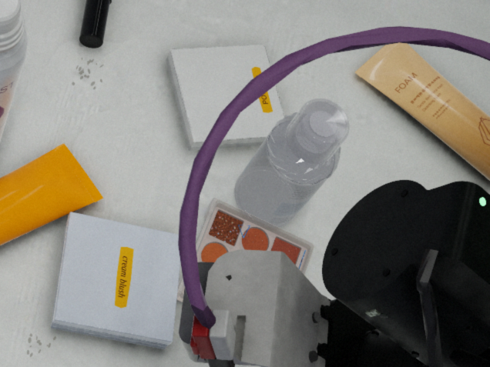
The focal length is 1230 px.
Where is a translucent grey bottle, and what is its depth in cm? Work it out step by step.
Location: (279, 189)
Opposite edges: (256, 152), (315, 193)
Apparent span = √((315 − 256)² + (193 − 152)²) = 72 px
Physical span ≈ 4.4 cm
Depth = focal length × physical span ÷ apparent span = 1230 × 4.4 ÷ 72 = 75.2 cm
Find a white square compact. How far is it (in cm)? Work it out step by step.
Location: (108, 291)
Opposite edges: (58, 269), (177, 291)
Apparent span = √((177 − 58)² + (291 − 269)²) = 121 px
Physical span ≈ 7.3 cm
Depth = focal length × physical span ÷ apparent span = 1230 × 7.3 ÷ 121 = 74.2 cm
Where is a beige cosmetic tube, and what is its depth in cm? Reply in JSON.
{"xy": [471, 129], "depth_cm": 84.0}
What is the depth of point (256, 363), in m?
0.54
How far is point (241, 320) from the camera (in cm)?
54.8
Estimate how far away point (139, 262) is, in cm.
74.0
